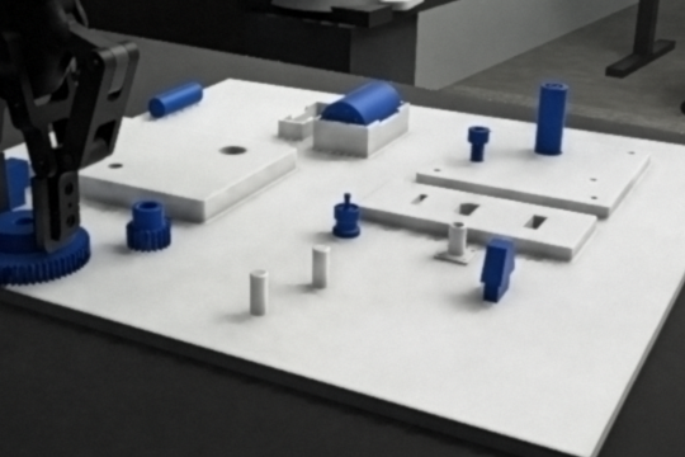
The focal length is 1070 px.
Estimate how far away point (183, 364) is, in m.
0.44
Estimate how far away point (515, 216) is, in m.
0.56
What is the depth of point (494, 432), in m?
0.38
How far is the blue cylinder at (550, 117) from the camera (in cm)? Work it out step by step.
Actual span ~ 4.4 cm
Edge pixels: (547, 155), (554, 82)
Span in the image = sqrt((554 - 547)**2 + (155 - 82)**2) = 73 px
Distance from the camera = focal length * actual span / span in the image = 1070 * 4.4 / 73 = 64.5 cm
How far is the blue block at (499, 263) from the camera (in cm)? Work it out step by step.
Actual span ~ 2.8 cm
Edge pixels: (491, 301), (504, 240)
Span in the image = sqrt((504 - 491)**2 + (301 - 240)**2) = 62 px
Distance from the camera = focal length * actual span / span in the image = 1070 * 2.8 / 62 = 48.3 cm
